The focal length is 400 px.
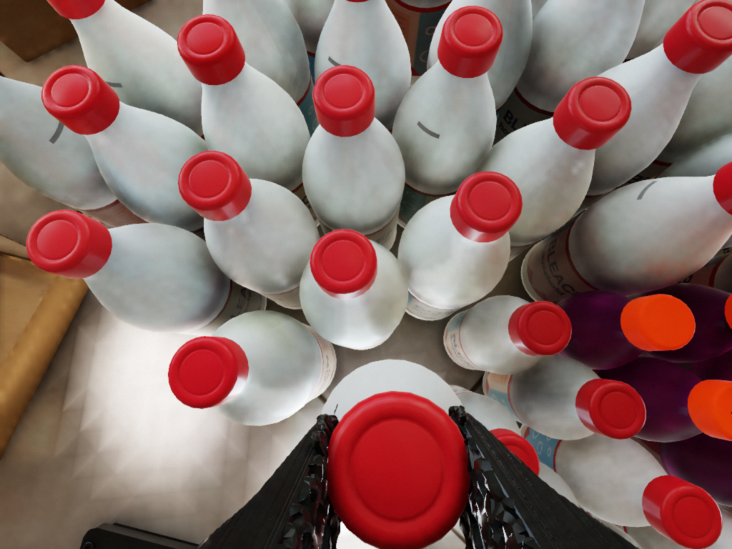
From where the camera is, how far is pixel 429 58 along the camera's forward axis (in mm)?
286

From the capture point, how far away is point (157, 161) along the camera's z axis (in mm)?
229

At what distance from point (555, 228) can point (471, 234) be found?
10.6 centimetres

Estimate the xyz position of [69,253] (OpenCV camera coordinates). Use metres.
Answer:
(-0.127, -0.009, 0.170)

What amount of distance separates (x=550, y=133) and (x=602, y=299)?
116 millimetres

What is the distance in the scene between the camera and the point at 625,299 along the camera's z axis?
0.244 m

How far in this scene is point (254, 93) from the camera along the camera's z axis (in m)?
0.220

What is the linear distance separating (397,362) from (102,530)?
347 millimetres

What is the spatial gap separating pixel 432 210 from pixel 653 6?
8.40 inches

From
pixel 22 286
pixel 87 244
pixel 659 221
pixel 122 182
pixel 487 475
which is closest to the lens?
pixel 487 475

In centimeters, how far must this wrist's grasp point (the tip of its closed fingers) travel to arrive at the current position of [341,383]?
4.3

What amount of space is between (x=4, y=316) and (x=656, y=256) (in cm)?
43.1

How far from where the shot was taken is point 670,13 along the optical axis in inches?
10.51

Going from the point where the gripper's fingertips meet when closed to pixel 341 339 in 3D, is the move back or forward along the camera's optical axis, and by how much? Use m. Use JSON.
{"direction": "forward", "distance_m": 0.134}

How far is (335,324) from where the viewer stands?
21.3 centimetres

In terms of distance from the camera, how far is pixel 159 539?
1.087 ft

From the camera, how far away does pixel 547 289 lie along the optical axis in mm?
334

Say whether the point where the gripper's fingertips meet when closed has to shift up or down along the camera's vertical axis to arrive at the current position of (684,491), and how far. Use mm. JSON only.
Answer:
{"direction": "down", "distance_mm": 66}

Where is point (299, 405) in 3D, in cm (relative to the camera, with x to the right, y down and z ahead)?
(-3.9, 7.7, 23.3)

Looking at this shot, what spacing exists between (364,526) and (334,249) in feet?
0.366

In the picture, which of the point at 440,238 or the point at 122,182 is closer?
the point at 440,238

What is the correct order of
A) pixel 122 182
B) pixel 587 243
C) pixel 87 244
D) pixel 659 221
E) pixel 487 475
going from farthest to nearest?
pixel 587 243 → pixel 122 182 → pixel 659 221 → pixel 87 244 → pixel 487 475

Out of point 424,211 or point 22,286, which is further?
point 22,286

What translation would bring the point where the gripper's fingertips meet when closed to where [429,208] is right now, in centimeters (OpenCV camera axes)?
(2.9, -7.6, 13.2)

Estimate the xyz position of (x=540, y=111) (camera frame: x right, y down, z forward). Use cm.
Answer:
(13.3, -12.5, 30.4)

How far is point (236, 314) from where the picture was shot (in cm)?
31.0

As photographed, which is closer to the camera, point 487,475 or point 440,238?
point 487,475
